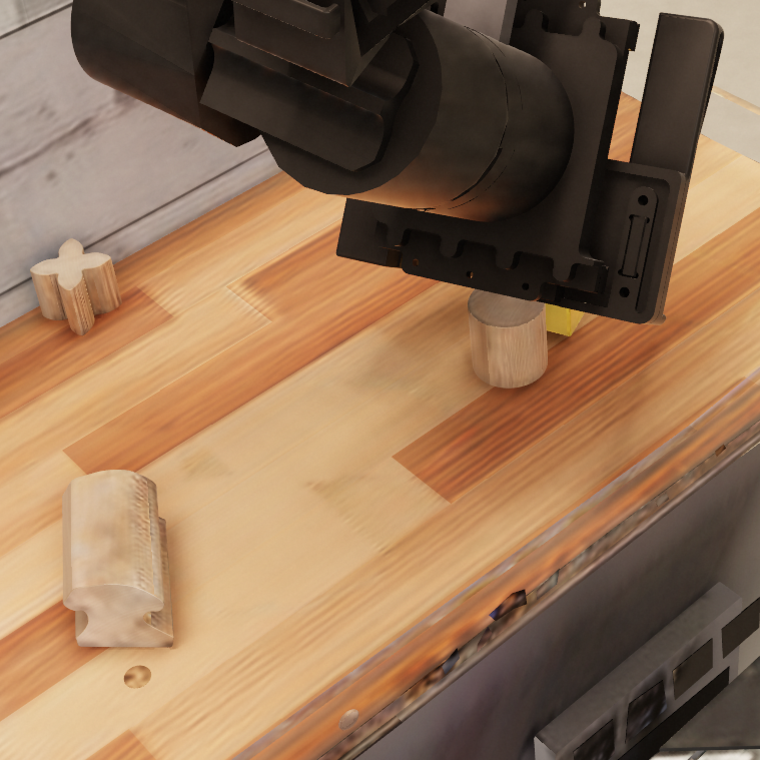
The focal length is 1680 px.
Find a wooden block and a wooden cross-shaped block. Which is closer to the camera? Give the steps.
Wooden block: at (125, 581), depth ≈ 52.6 cm
Wooden cross-shaped block: at (64, 293), depth ≈ 65.7 cm
Depths: 52.6 < 65.7
Closer: wooden block
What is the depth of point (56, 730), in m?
0.522
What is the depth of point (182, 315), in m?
0.672
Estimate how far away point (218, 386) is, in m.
0.637
